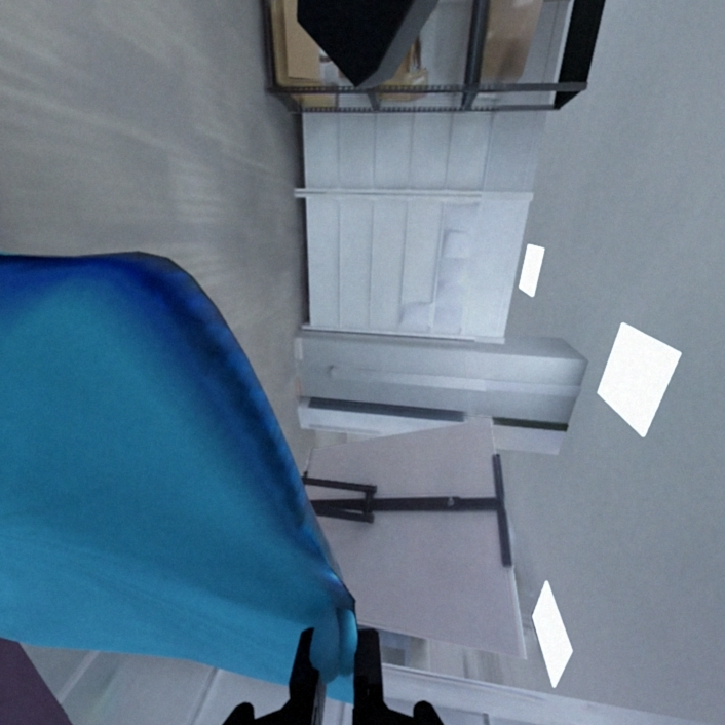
How far off is the spot at pixel [428, 451] from whoever took this picture?
a: 92.3 inches
b: 59.1 inches
c: 24.2 inches
d: 37.8 inches
Answer:
d
How far off is the spot at pixel [31, 691] from whoever took this picture?
a: 26.8 inches
b: 16.7 inches
Answer:
b
How far off is the spot at pixel [90, 627] from whoever took this picture?
a: 7.6 inches
b: 25.6 inches
c: 14.0 inches
Answer:
a
How far off is the spot at pixel [358, 708] from whoever took this picture?
a: 3.4 inches
b: 2.3 inches
c: 5.2 inches
d: 7.9 inches
Answer:
a
How far off is the spot at pixel [29, 564] from whoever took this picture?
a: 10.2 inches
b: 5.7 inches
Answer:
b
How far off is the spot at pixel [327, 560] from whoever took this picture?
a: 6.0 inches
b: 10.6 inches
c: 1.9 inches
d: 3.4 inches
Answer:
d
